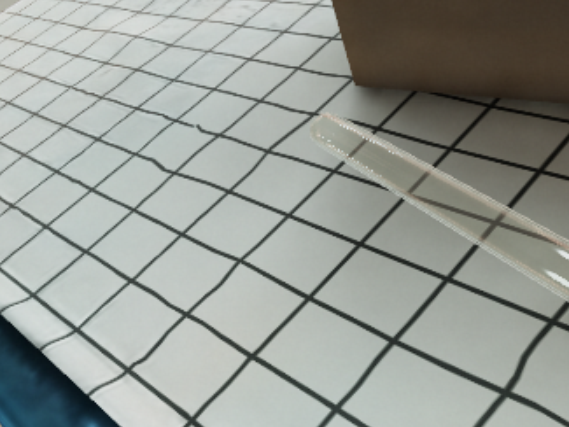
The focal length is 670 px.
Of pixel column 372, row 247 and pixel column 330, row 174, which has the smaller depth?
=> Pixel column 372, row 247.
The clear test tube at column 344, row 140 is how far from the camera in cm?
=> 36 cm.
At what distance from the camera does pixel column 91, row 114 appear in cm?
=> 51 cm.
